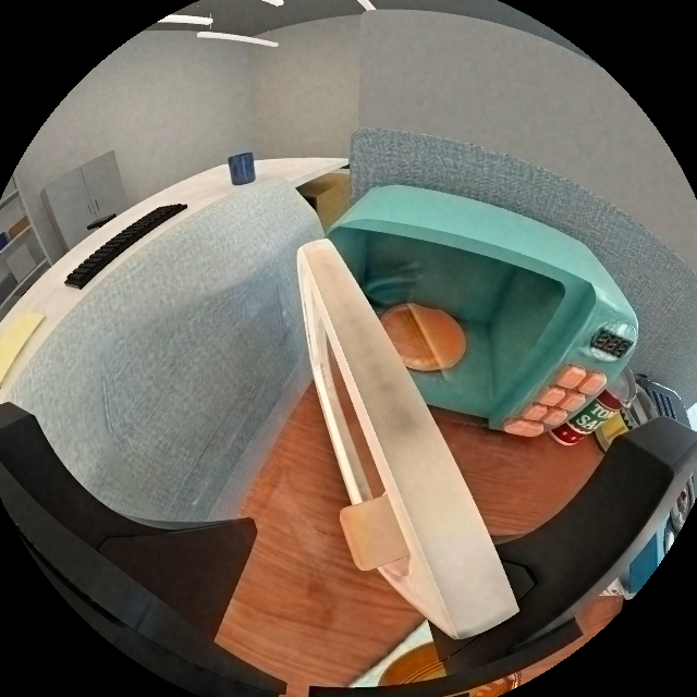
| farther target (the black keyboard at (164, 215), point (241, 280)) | black keyboard at (164, 215) |
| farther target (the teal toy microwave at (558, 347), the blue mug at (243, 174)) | blue mug |
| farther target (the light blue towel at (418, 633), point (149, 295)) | point (149, 295) |
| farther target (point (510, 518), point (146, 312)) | point (146, 312) |
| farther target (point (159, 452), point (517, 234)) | point (159, 452) |
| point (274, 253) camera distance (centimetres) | 29 |
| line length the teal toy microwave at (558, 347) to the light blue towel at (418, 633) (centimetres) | 21 |
